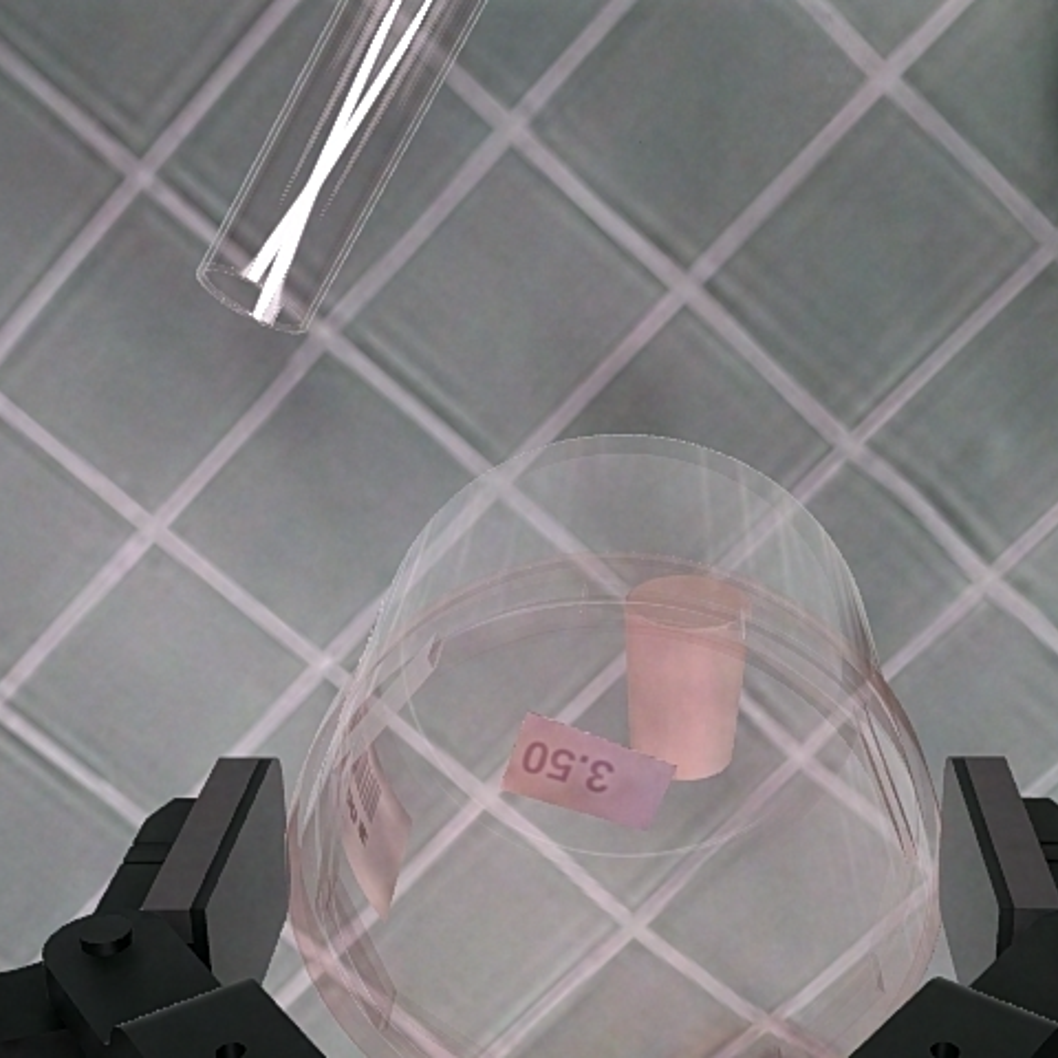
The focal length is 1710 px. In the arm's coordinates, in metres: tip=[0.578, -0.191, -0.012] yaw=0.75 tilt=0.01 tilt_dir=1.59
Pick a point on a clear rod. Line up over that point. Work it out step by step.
Clear rod: at (331, 142)
Where the gripper would land: (623, 624)
Gap right in the image: about -0.044 m
Gap up in the image: about 0.075 m
Image right, in the arm's axes = (cos(yaw), sin(yaw)) = (cos(0.75), sin(0.75)) = (0.732, 0.682)
Image up, in the arm's axes = (-sin(yaw), cos(yaw)) = (-0.682, 0.732)
Move = gap right * image right + gap up * image up = -0.044 * (0.732, 0.682) + 0.075 * (-0.682, 0.732) = (-0.083, 0.025) m
New position = tip + move = (0.578, -0.191) + (-0.083, 0.025) = (0.495, -0.166) m
Distance to move = sqrt((-0.083)^2 + 0.025^2) = 0.087 m
Lined up before the move (within 0.02 m)? 0.087 >= 0.02, so no
